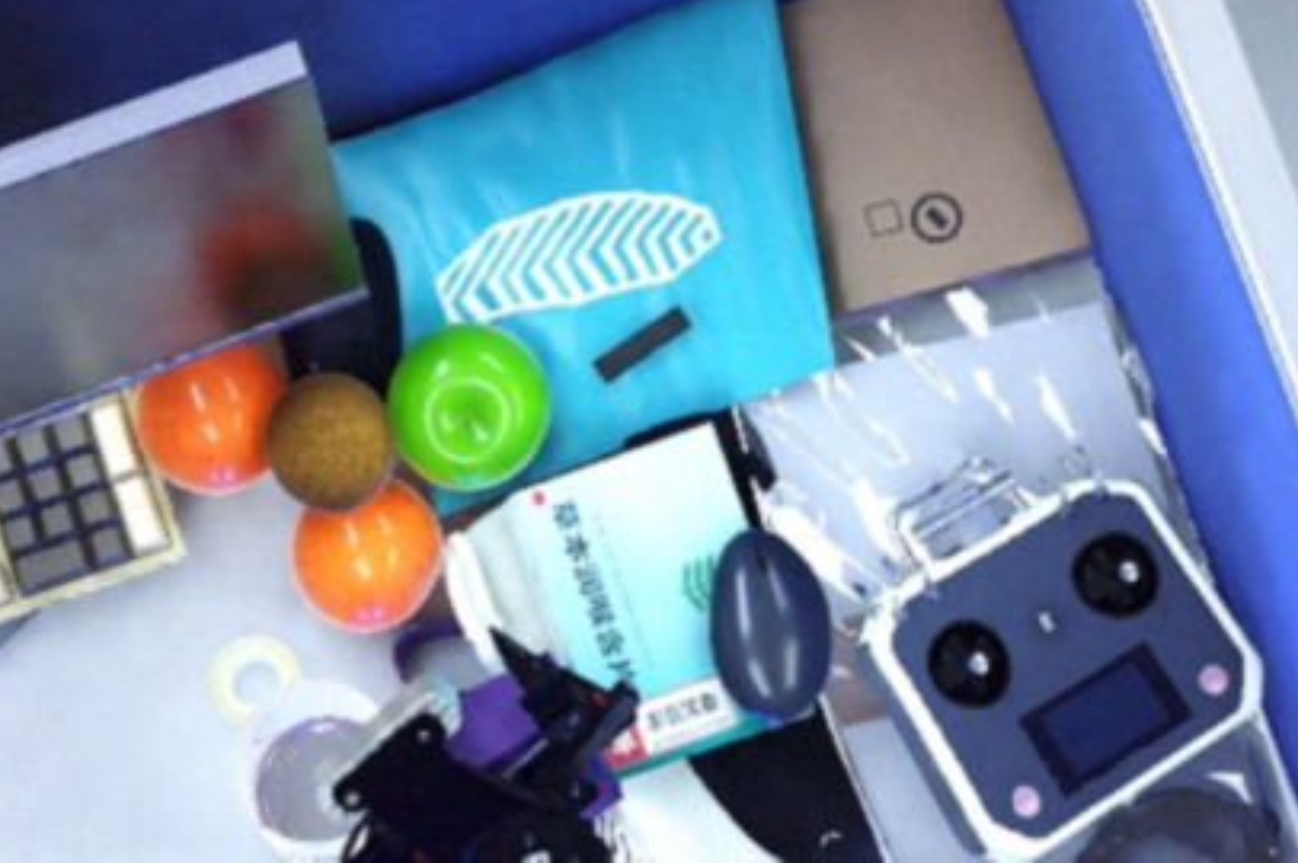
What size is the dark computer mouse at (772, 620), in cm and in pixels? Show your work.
Physical size ~ 8.9 cm
Endpoints: (772, 534), (772, 721)
Size in the image = 721 - 534 = 187 px
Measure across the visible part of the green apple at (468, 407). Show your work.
Physical size ~ 8.0 cm
Endpoints: (468, 323), (468, 489)
Size in the image = 489 - 323 = 166 px
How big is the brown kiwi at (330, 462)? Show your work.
Physical size ~ 6.7 cm
Endpoints: (330, 374), (330, 514)
Size in the image = 514 - 374 = 140 px
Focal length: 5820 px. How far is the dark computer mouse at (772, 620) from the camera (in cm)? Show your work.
Depth = focal length * physical size / size in the image = 5820 * 8.9 / 187 = 277.0 cm
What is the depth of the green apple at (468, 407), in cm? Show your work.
Depth = focal length * physical size / size in the image = 5820 * 8.0 / 166 = 280.5 cm
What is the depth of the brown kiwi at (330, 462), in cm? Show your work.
Depth = focal length * physical size / size in the image = 5820 * 6.7 / 140 = 278.5 cm
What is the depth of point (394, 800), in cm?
259.3
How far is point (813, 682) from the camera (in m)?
2.754
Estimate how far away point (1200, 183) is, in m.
2.509
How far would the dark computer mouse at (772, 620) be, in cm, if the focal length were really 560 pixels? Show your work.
Depth = focal length * physical size / size in the image = 560 * 8.9 / 187 = 26.7 cm
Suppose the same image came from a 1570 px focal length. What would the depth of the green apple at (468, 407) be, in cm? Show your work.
Depth = focal length * physical size / size in the image = 1570 * 8.0 / 166 = 75.7 cm
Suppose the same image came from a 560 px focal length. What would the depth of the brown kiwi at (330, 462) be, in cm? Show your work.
Depth = focal length * physical size / size in the image = 560 * 6.7 / 140 = 26.8 cm
